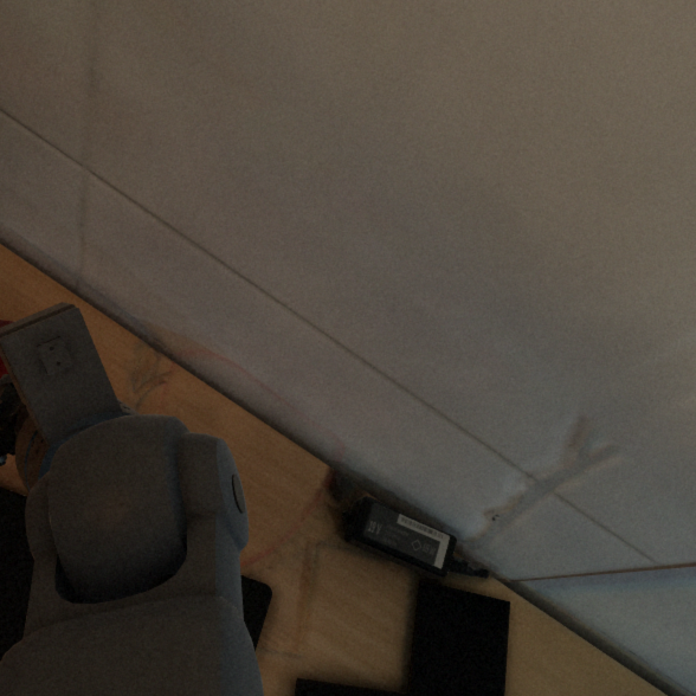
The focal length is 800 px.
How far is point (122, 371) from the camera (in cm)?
74.2
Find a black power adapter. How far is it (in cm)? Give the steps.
Position in the image: (427, 556)
Edges: (343, 513), (488, 577)
Apparent size = sqrt((488 - 343)^2 + (577 - 513)^2) = 158 px
Actual size: about 15.8 cm
Distance = focal length * actual size / apparent size = 800 * 15.8 / 158 = 80.0 cm
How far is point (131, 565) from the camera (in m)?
0.343
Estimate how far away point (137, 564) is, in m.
0.343
